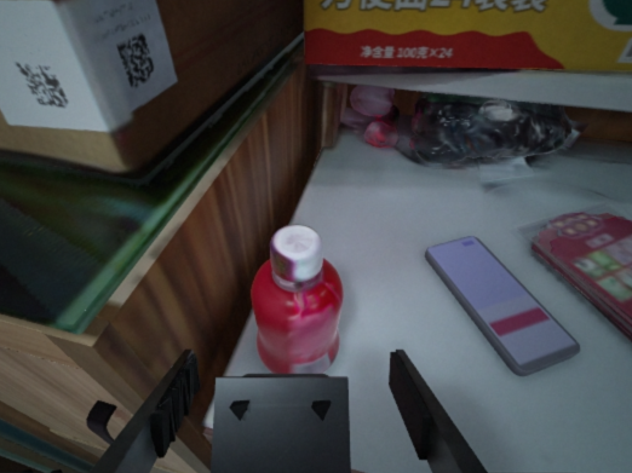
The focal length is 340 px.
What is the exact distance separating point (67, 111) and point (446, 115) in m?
0.459

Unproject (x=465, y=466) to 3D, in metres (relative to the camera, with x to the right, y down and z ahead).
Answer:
(0.045, 0.069, 0.104)

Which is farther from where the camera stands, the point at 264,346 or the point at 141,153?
the point at 264,346

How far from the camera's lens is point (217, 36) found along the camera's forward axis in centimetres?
30.0

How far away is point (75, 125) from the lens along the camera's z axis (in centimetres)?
22.5

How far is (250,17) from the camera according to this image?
0.348m

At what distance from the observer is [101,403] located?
0.867 feet

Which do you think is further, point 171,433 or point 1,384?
point 1,384

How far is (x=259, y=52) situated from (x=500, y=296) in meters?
0.371

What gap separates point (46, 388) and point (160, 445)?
0.245m

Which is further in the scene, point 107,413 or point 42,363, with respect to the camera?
point 107,413

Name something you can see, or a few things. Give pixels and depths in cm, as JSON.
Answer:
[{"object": "wooden cabinet", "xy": [91, 405], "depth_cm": 29.1}, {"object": "red card packet", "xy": [627, 255], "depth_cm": 39.3}, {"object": "pink lumps", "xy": [385, 123], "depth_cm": 56.1}, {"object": "red drink bottle", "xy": [303, 306], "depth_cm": 23.3}, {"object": "phone", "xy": [515, 310], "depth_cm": 34.7}]

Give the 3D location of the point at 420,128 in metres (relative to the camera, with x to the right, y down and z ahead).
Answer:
(0.156, -0.161, 0.519)

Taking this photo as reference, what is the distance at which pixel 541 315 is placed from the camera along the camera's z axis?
344 mm

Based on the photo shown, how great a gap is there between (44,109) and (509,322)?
16.51 inches

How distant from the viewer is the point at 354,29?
391mm

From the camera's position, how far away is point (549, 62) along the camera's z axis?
0.413 metres

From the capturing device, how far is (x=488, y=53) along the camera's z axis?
0.407 m
